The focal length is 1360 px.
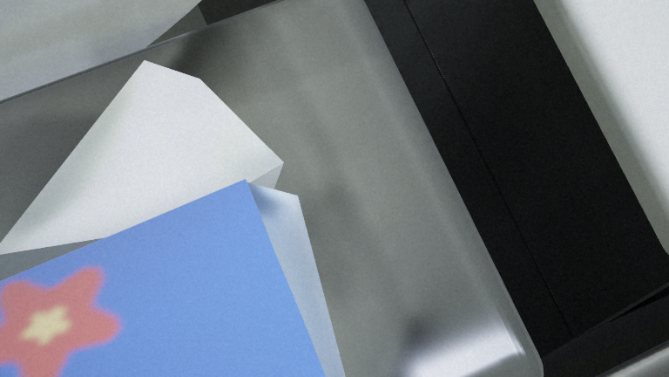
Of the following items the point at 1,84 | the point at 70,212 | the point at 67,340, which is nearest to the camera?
the point at 67,340

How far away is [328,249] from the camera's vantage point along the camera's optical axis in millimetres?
534

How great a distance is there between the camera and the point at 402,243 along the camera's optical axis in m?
0.54

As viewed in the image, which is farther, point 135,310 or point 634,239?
point 634,239

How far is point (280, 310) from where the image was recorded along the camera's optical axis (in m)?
0.43

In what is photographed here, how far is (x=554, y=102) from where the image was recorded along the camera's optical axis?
0.54m

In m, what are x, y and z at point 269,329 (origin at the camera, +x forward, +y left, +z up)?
(0.429, 0.020, -0.044)

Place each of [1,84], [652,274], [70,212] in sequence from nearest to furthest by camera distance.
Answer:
[70,212] < [652,274] < [1,84]

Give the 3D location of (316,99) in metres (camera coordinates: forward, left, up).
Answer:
(0.552, 0.007, 0.036)

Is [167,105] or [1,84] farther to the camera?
[1,84]

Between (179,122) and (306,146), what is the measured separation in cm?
7.9

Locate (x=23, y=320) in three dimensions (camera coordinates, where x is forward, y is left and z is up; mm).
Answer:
(422, 96, -41)

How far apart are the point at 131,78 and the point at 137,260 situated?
0.08 meters

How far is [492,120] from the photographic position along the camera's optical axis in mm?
604

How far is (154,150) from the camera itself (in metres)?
0.48

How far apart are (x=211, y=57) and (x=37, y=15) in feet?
0.33

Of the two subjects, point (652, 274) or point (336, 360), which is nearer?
point (336, 360)

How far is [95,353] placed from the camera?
42.0 cm

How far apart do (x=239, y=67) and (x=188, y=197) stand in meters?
0.10

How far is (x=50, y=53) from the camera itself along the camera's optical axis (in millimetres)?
532

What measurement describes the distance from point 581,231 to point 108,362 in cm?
22.5

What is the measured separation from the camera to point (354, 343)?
52.5cm

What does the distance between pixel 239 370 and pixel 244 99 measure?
0.510 ft
